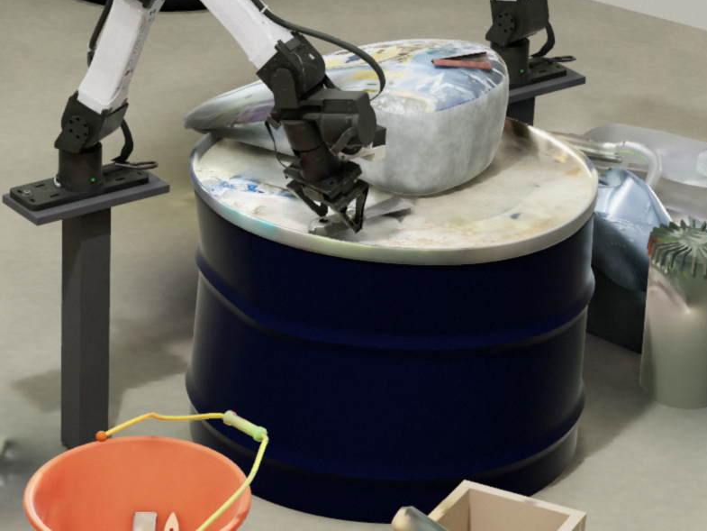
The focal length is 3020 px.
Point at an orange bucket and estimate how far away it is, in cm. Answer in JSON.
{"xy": [131, 464], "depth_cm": 412.7}
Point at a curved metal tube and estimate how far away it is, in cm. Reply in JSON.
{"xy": [657, 161], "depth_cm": 511.6}
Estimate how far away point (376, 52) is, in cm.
452.9
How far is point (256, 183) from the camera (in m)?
4.40
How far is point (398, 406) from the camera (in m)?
4.28
